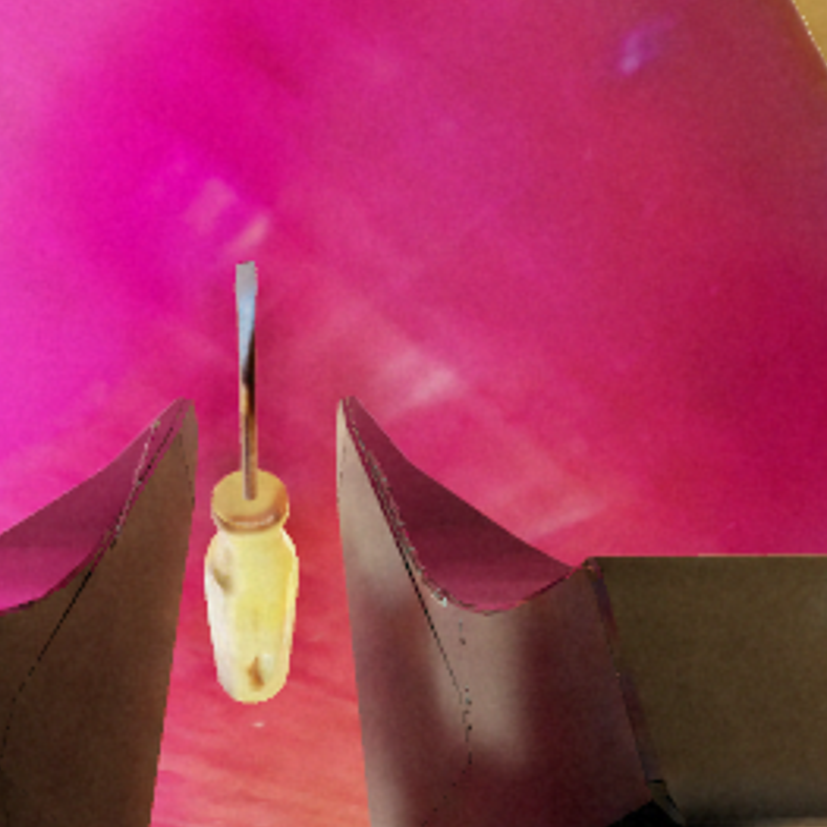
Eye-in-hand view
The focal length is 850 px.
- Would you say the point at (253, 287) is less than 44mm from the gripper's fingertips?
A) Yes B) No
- A) Yes
